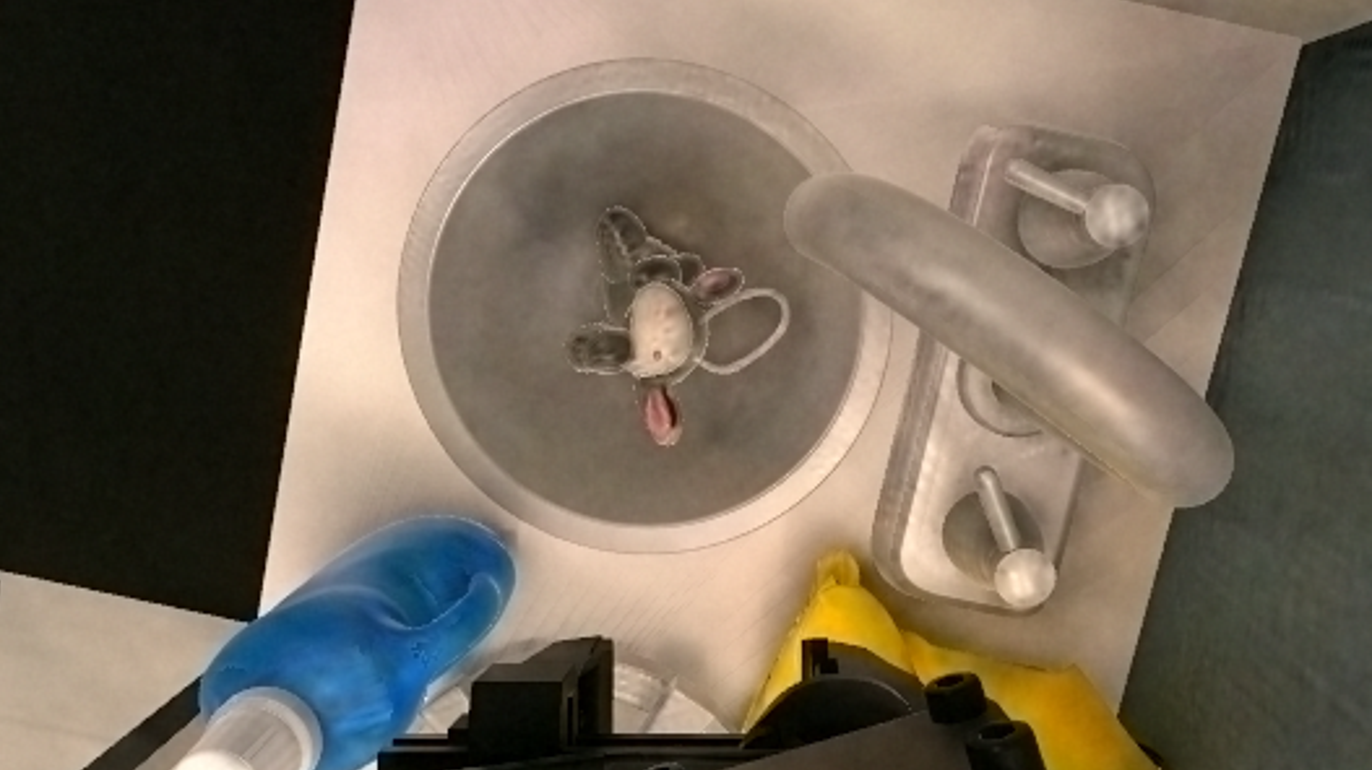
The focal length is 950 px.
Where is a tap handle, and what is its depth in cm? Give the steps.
Pixel: (1014, 542)
Opposite edges: (963, 574), (1032, 515)
Apparent size = √((1032 − 963)² + (574 − 515)²) = 91 px
Real size ≈ 2.7 cm
Distance from the camera = focal length × real size ÷ apparent size = 950 × 2.7 ÷ 91 = 28.2 cm
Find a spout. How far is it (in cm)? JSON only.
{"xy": [954, 282], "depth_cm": 14.9}
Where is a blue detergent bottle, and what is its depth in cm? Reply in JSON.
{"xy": [357, 607], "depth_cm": 23.9}
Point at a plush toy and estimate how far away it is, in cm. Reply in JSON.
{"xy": [654, 297], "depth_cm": 31.3}
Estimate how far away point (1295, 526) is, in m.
0.254
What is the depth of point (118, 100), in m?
0.795
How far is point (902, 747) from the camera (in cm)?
6.9
